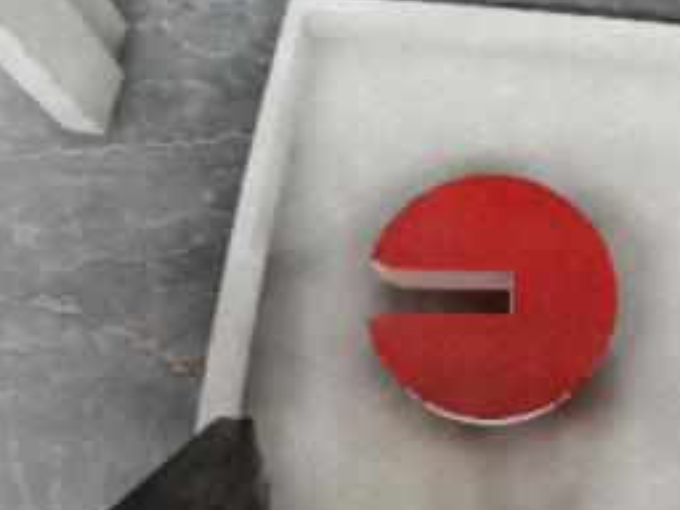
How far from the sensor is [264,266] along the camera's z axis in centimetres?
15.5

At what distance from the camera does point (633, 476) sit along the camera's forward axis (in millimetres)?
131

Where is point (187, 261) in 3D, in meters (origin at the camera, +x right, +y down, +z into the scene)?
(-0.035, 0.002, 0.177)

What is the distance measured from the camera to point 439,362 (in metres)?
0.13

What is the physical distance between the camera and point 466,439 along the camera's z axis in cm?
13.9

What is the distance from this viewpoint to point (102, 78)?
0.18m

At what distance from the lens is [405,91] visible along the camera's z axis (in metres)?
0.16

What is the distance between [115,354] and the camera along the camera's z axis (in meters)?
0.17

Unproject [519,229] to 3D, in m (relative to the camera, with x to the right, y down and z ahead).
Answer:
(0.031, -0.004, 0.133)

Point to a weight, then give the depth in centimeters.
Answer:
(561, 309), 12.8 centimeters

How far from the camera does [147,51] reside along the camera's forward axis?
19.5cm
